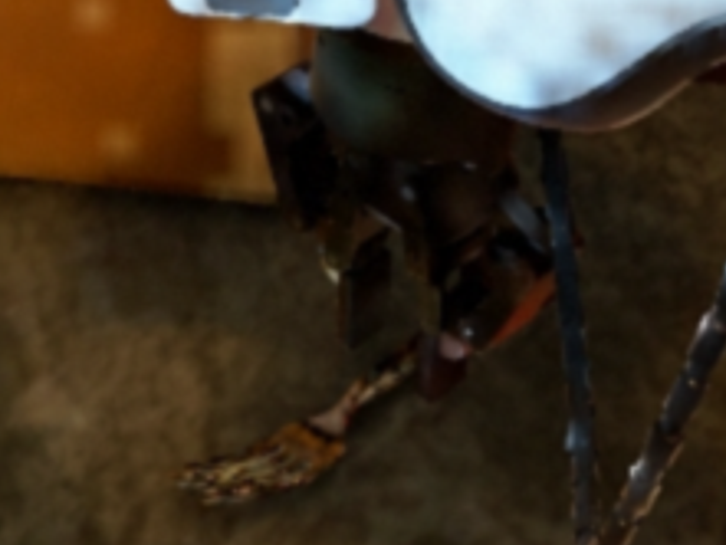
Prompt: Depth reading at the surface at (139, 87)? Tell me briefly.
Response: Roughly 117.9 cm from the viewpoint.

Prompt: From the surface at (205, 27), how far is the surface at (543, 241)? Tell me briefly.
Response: approx 20.2 cm

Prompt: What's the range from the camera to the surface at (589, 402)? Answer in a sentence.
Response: The surface at (589, 402) sits about 94.6 cm away.

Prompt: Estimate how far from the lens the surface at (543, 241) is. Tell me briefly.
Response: Approximately 101.5 cm.

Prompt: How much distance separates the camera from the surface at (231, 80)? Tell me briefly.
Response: Approximately 116.7 cm.

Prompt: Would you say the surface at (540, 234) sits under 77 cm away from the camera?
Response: no

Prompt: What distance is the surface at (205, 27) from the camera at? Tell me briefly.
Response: Approximately 115.3 cm.

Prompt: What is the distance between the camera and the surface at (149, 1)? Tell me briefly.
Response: About 115.0 cm.

